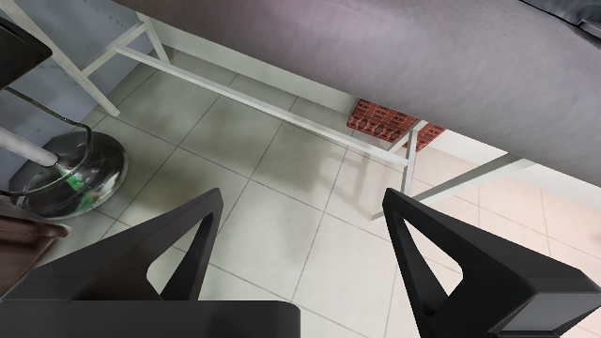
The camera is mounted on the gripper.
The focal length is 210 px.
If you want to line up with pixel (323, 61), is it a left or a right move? right
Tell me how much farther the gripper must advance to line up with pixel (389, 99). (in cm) 19.2
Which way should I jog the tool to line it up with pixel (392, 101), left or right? right
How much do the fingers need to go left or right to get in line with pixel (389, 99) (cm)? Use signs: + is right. 12.0
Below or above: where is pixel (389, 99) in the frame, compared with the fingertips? above
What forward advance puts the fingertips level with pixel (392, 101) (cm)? 19.1
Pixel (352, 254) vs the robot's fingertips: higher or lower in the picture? lower
